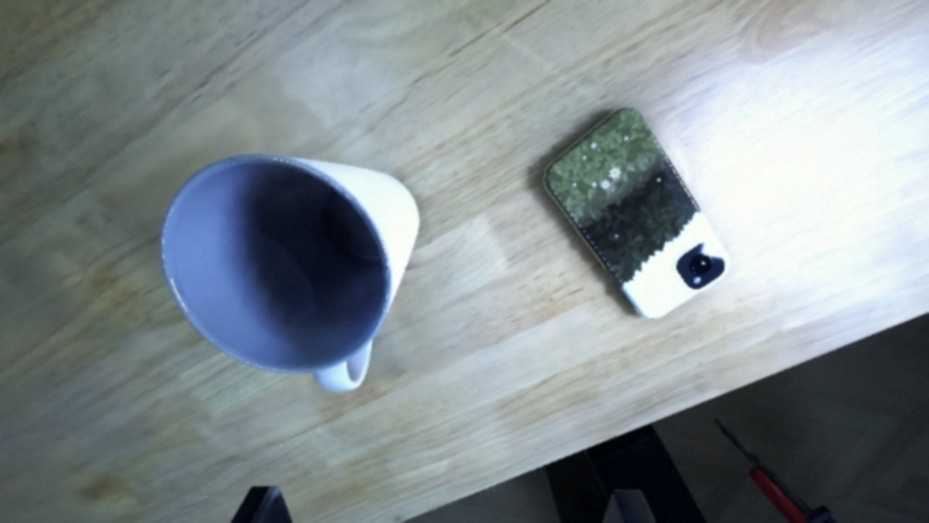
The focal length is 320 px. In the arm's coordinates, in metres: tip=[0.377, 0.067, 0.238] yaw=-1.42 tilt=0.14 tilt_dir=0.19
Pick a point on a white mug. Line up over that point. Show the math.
White mug: at (286, 289)
Where the gripper would land: (459, 280)
Gap right in the image: about -0.090 m
Gap up in the image: about 0.023 m, after correcting for the viewing angle (in raw pixels, the point is below the landing spot)
Image right, in the arm's axes = (cos(yaw), sin(yaw)) = (cos(-1.42), sin(-1.42)) = (0.150, -0.989)
Image up, in the arm's axes = (-sin(yaw), cos(yaw)) = (0.989, 0.150)
Move = gap right * image right + gap up * image up = -0.090 * (0.150, -0.989) + 0.023 * (0.989, 0.150) = (0.009, 0.092) m
New position = tip + move = (0.377, 0.067) + (0.009, 0.092) = (0.386, 0.159) m
Distance to move = sqrt(0.009^2 + 0.092^2) = 0.092 m
Lined up already (within 0.02 m)? 0.092 >= 0.02, so no
